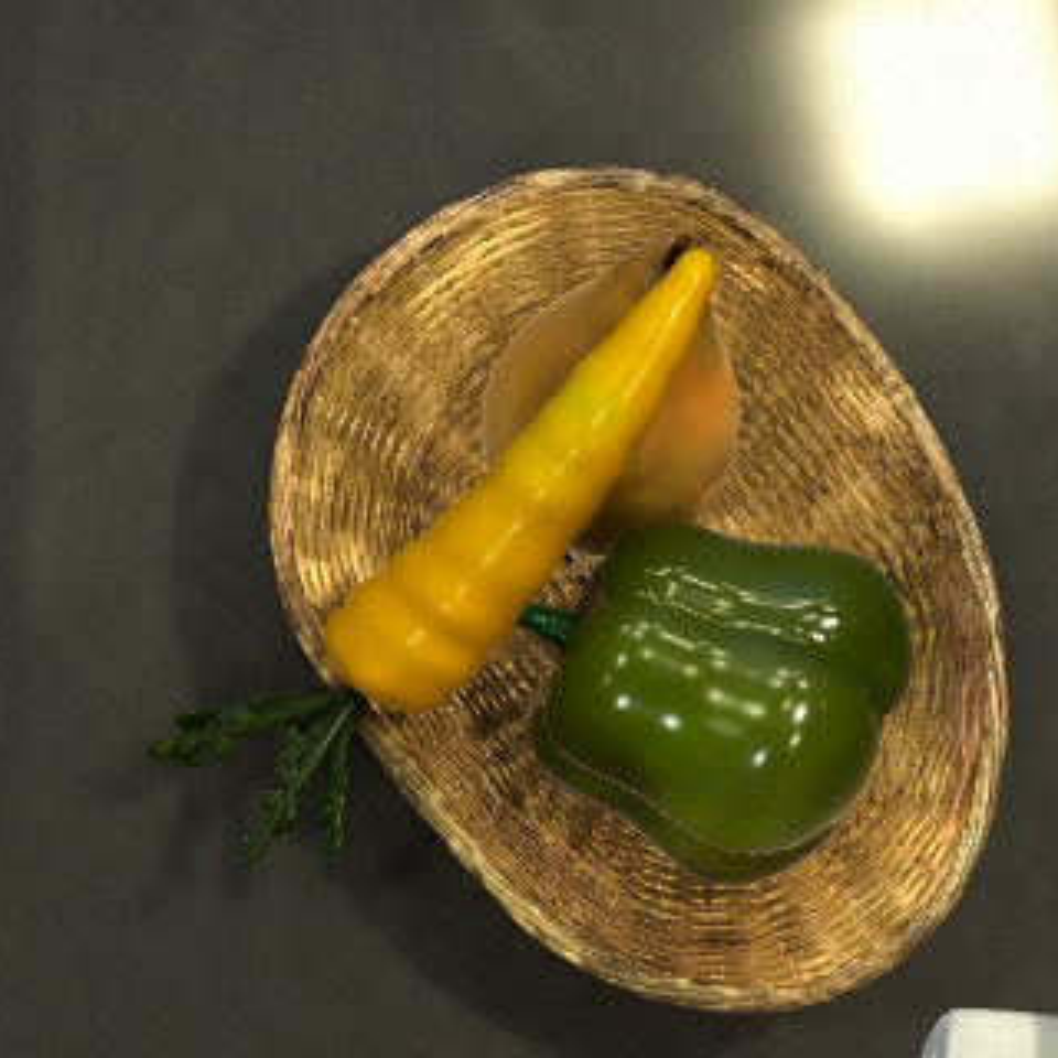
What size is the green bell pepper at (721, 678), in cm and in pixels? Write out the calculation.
Physical span ~ 9.2 cm
Endpoints: (582, 586), (869, 777)
Span in pixels = sqrt((869 - 582)**2 + (777 - 586)**2) = 345 px
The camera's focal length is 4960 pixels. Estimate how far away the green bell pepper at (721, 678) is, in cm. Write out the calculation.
Depth = focal length * physical span / span in pixels = 4960 * 9.2 / 345 = 132.3 cm
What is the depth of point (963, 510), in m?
1.259
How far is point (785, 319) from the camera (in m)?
1.286
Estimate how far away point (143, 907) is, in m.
1.304
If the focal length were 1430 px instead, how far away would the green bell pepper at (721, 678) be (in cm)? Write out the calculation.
Depth = focal length * physical span / span in pixels = 1430 * 9.2 / 345 = 38.1 cm
